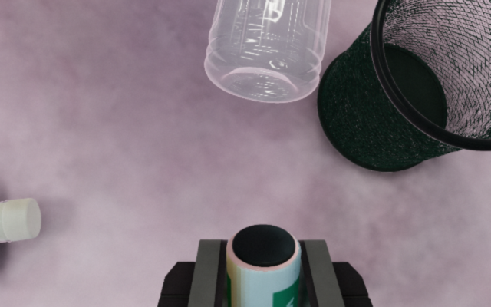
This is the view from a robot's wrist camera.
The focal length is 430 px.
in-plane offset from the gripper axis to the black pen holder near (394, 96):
right: 5.6 centimeters and up: 1.8 centimeters
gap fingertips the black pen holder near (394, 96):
10.6 centimeters
